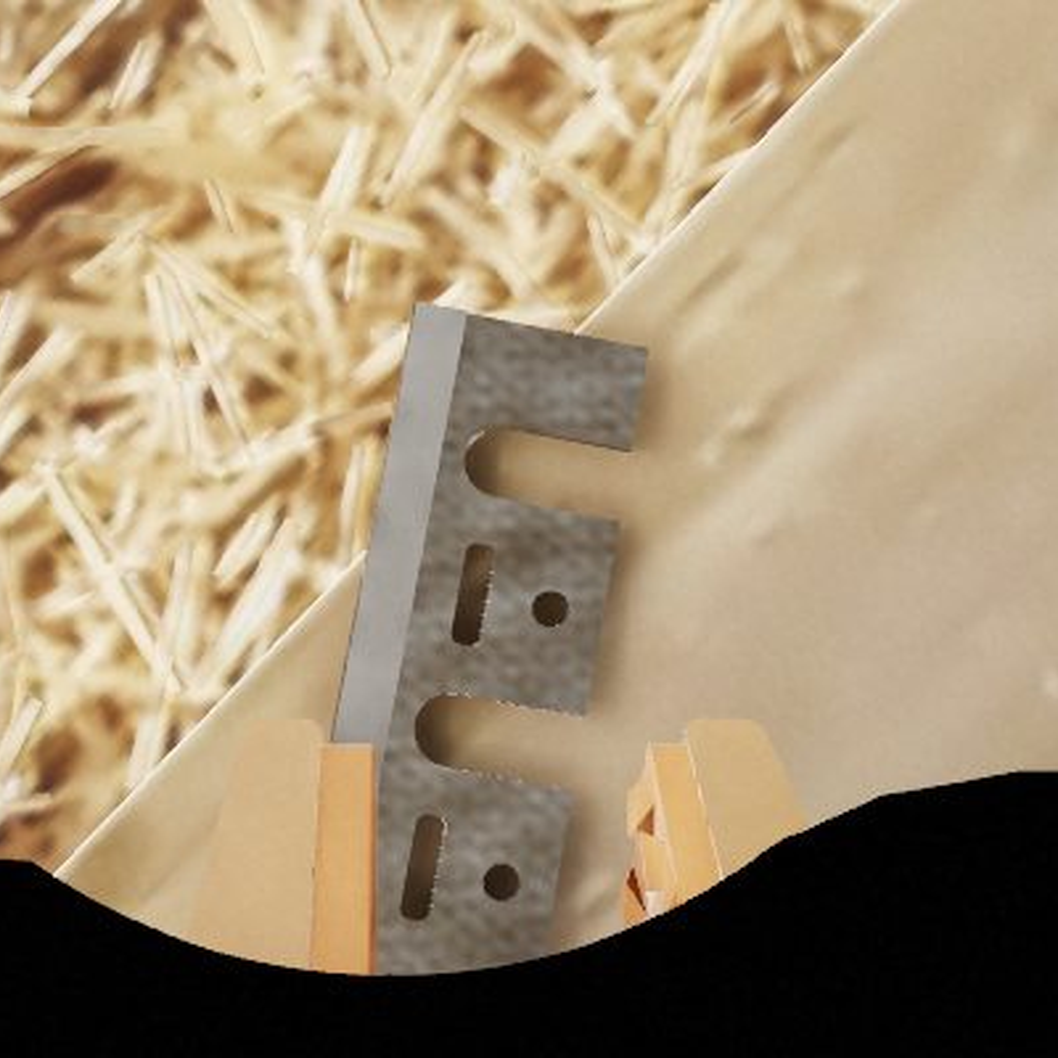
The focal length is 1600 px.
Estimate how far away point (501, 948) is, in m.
0.16
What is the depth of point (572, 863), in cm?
16.1
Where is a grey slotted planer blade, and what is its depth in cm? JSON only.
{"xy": [535, 366], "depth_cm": 16.4}
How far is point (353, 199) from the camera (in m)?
0.23
